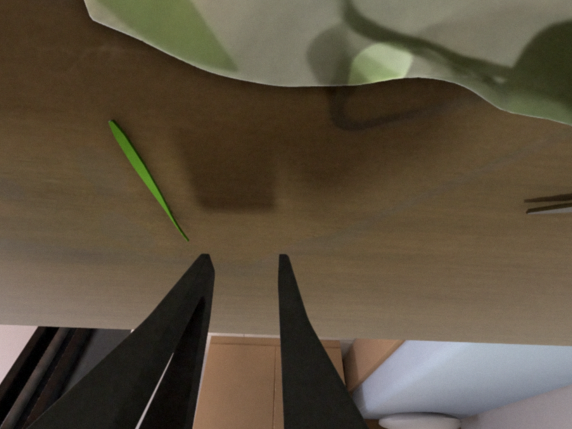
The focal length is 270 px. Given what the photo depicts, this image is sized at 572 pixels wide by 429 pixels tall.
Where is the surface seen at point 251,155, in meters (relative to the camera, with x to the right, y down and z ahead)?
(-0.018, -0.031, 0.139)

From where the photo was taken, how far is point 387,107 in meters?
0.12

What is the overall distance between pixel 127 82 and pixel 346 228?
0.14m

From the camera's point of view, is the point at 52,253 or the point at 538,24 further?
the point at 52,253

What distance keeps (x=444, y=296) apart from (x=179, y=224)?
23.0cm

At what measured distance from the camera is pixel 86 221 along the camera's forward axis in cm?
17.7

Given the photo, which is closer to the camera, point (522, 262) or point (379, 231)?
point (379, 231)

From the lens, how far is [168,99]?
118mm

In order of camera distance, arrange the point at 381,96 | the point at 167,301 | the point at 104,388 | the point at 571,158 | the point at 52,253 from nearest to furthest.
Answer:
the point at 104,388 → the point at 167,301 → the point at 381,96 → the point at 571,158 → the point at 52,253

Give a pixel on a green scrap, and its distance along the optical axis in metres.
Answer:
(117,128), 0.126 metres

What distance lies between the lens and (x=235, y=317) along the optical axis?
0.28 meters

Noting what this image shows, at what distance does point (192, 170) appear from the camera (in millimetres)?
146

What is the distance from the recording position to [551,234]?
0.594 ft

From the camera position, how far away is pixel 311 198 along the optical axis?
0.523 ft

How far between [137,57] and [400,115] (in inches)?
4.47

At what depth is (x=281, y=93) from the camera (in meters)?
0.12

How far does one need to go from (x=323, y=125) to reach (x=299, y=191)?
1.68 inches

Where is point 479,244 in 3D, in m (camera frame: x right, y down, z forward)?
(0.135, 0.020, 0.189)
